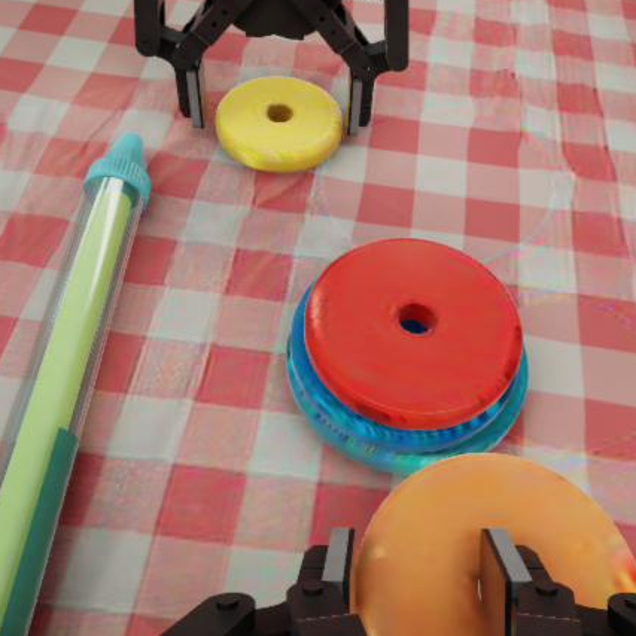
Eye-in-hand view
What's the z-distance of pixel column 438, row 520 from the camera?
Answer:
20.5 cm
Give the depth of the red ring disc at column 447, row 389 relative to the camera.
Answer:
28.1 cm
Need the farther of the yellow ring disc at column 270, row 130 and pixel column 431, row 615 from the camera.
Answer:
the yellow ring disc at column 270, row 130
Tell me the distance from the viewpoint to the toy pump at column 75, row 344.
Answer:
30.8 cm
How far would I have to move to get from the toy pump at column 75, row 344 to pixel column 320, row 565 in a straight line?
Answer:
17.4 cm
quick check: pixel column 365, row 105 or pixel column 320, row 565 closer to cam?
Answer:
pixel column 320, row 565
